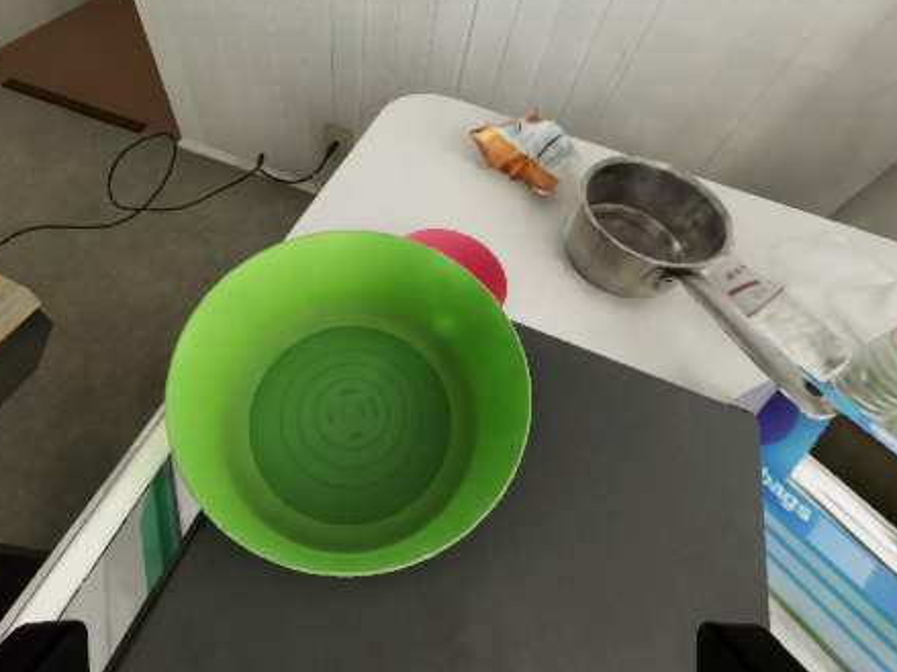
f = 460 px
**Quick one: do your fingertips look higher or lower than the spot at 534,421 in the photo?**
lower

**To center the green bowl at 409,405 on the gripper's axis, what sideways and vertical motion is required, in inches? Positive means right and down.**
(+0.3, +0.4)

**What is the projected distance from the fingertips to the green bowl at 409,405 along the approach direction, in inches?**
5.0

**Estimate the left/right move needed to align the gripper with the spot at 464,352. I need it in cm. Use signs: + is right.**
+3.1

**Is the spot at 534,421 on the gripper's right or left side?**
right

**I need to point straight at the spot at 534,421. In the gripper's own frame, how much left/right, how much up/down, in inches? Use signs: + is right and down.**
(+2.4, +0.7)

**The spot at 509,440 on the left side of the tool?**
no

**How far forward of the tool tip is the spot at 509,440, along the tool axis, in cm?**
8.6

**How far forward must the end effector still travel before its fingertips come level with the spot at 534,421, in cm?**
12.9

